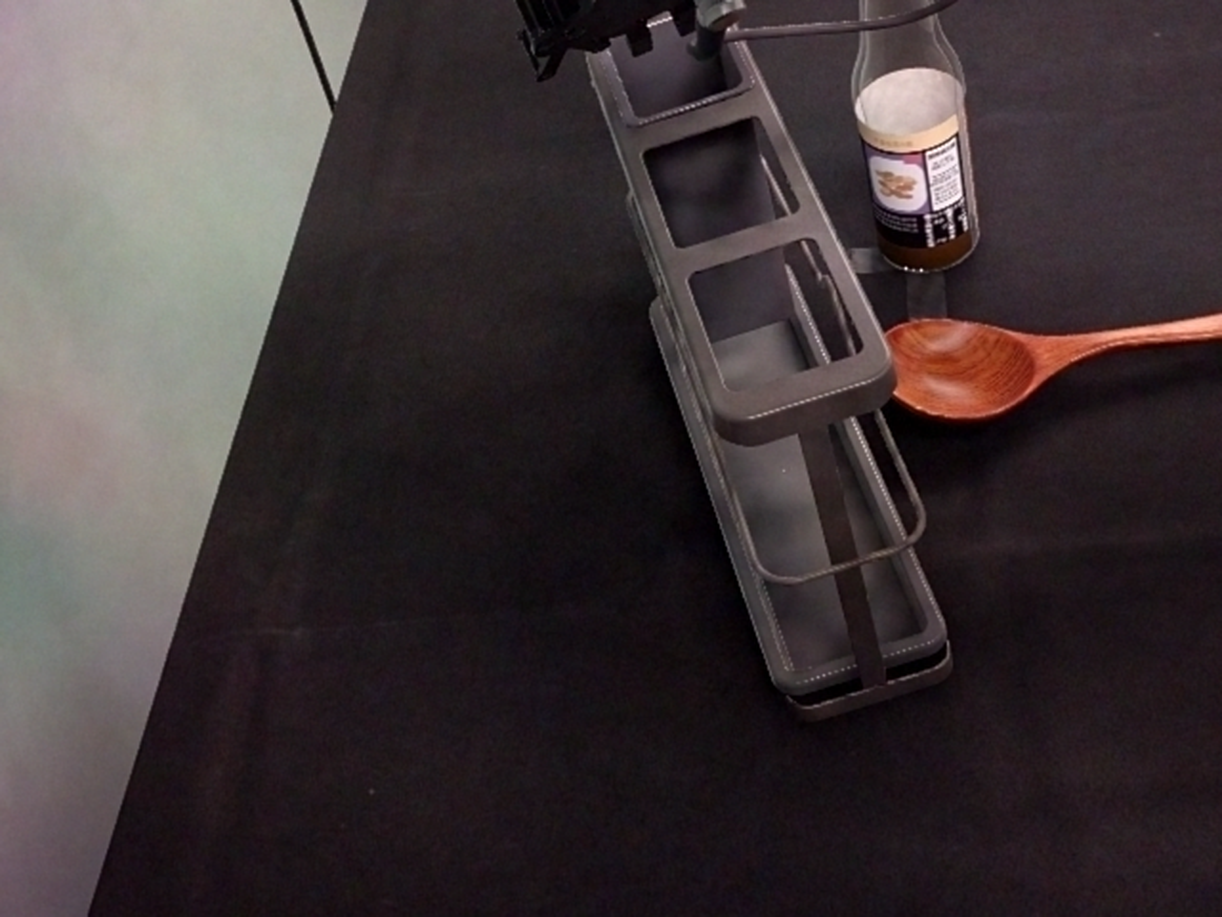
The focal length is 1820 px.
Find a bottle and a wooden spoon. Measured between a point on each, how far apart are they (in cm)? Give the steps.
Bottle: pixel (927, 111), depth ≈ 75.6 cm
Wooden spoon: pixel (934, 369), depth ≈ 77.6 cm
Difference in the image plane ≈ 10.6 cm
Depth difference = 77.6 − 75.6 = 2.0 cm
Straight-line distance = √(difference in the image plane² + depth difference²) = √(10.6² + 2.0²) = 10.8 cm
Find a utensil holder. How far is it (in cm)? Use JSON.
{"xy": [842, 381], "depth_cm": 56.5}
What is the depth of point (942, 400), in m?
0.764
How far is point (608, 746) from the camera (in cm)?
69.0
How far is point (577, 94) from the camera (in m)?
0.980
